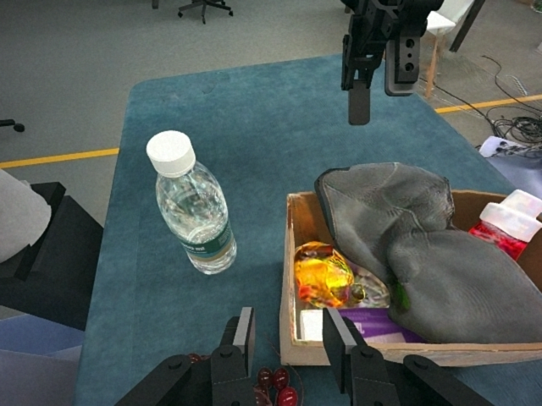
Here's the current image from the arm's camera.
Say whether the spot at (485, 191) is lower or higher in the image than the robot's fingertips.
higher
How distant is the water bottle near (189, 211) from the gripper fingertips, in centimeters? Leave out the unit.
13.2
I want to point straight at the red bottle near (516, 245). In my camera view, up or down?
up
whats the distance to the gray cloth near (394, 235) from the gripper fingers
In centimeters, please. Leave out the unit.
15.7
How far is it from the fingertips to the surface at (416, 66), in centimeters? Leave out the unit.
19.2
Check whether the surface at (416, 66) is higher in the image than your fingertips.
yes
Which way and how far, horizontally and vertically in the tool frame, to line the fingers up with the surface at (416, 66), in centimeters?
right by 9.1; up by 16.2
